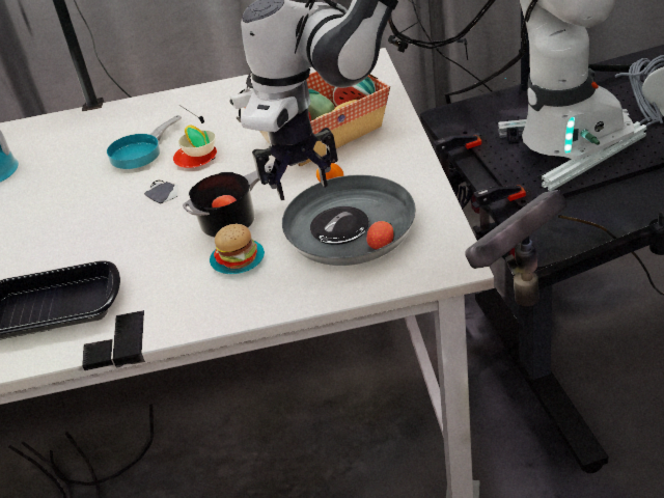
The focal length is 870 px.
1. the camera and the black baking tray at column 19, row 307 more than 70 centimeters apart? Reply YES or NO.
YES.
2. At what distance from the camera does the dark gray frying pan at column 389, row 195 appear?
Around 167 centimeters.
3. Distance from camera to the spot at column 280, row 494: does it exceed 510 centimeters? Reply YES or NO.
NO.
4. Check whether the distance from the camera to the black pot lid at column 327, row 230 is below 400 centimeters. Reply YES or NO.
YES.
